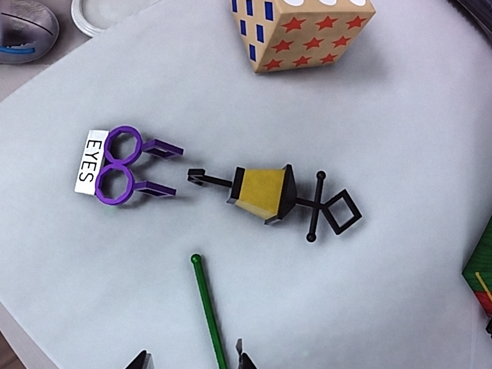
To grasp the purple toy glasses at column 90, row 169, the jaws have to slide left.
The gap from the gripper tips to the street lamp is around 8.5 cm.
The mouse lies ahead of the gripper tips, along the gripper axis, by 15.0 cm.
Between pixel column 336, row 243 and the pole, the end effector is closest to the pole.
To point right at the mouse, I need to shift 15.5 cm left and 14.7 cm up.
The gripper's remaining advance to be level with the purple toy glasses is 7.6 cm.
